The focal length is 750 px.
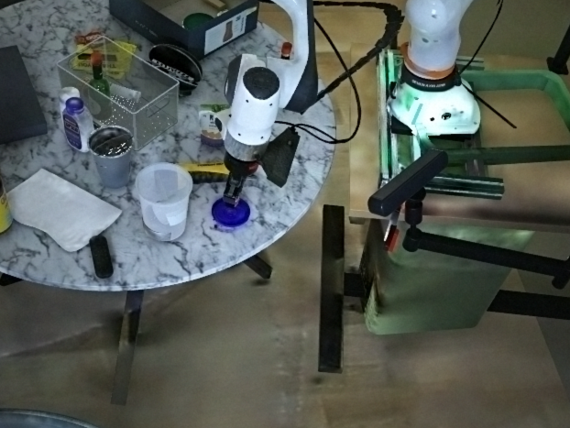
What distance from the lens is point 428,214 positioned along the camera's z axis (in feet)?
5.437

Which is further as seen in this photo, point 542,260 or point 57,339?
point 57,339

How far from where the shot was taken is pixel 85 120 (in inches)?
66.38

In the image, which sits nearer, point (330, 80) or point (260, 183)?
point (260, 183)

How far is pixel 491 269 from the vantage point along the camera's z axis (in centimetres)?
214.6

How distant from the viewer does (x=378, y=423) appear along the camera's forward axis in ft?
7.140

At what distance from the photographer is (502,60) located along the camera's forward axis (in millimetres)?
2029

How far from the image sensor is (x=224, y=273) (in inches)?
96.89

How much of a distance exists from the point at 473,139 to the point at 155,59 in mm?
843

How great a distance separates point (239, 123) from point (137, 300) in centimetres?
89.2

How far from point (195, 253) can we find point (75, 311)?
2.865 ft

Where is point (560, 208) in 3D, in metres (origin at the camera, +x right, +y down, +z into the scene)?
(0.622, -0.012, 1.691)

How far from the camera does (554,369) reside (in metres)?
2.346

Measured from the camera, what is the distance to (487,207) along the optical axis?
1.681 m

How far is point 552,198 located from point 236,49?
91.8 centimetres

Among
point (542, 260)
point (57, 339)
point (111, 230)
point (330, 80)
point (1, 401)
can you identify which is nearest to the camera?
point (542, 260)

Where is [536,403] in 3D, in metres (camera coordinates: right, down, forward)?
(0.761, 0.574, 2.264)
